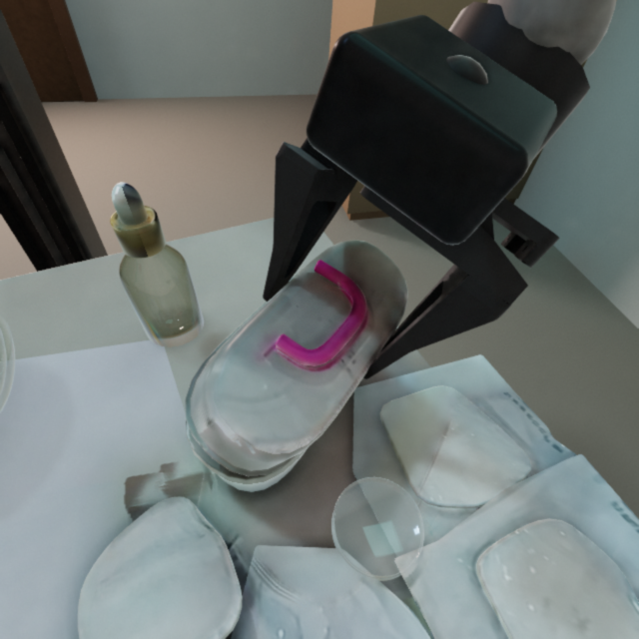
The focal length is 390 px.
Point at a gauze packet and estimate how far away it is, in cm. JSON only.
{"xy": [434, 428], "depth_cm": 24.5}
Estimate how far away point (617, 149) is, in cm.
134.5
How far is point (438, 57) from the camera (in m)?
0.077
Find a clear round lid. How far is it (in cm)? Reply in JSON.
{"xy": [367, 503], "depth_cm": 21.4}
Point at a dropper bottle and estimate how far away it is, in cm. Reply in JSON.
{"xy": [180, 318], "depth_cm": 26.4}
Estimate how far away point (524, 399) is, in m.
1.141
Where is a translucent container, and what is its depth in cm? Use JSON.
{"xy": [228, 408], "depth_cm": 15.1}
